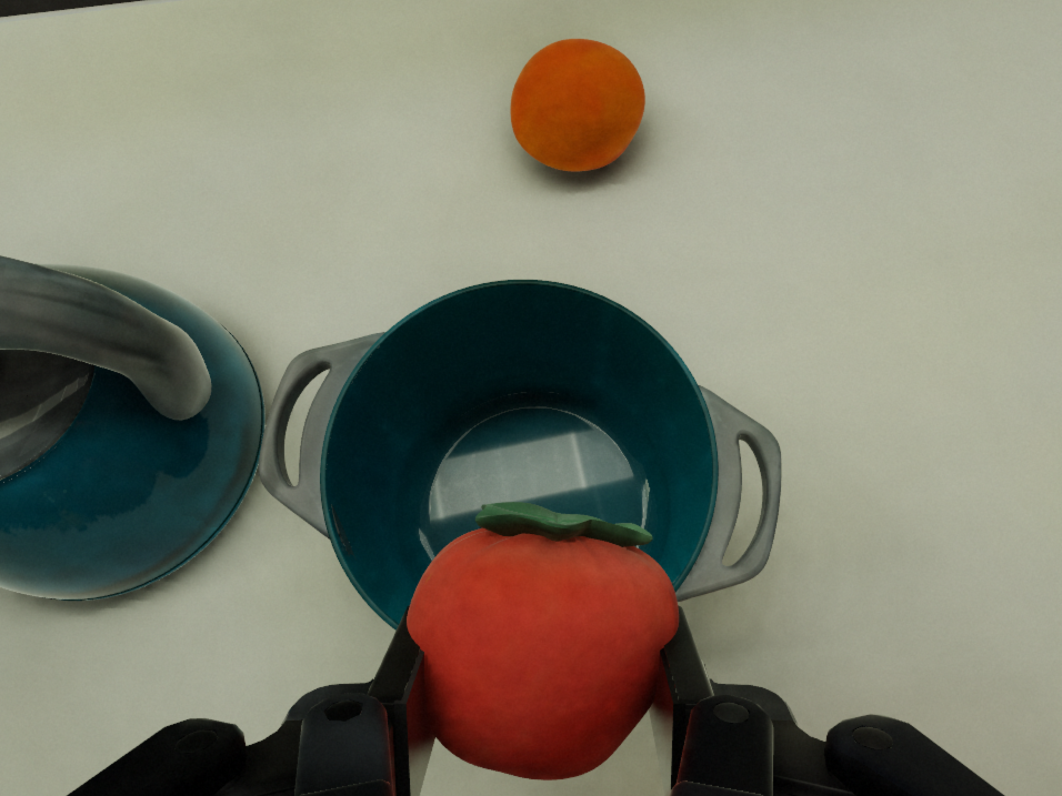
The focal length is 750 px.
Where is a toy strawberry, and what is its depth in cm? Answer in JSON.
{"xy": [575, 679], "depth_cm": 12.5}
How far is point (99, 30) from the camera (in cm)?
36.6
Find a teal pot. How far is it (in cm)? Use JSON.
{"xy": [595, 433], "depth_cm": 29.9}
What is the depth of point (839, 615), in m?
0.28
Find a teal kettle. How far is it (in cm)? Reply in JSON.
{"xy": [91, 516], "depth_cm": 24.1}
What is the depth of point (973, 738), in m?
0.27
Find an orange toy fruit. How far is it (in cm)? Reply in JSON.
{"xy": [570, 111], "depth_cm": 30.2}
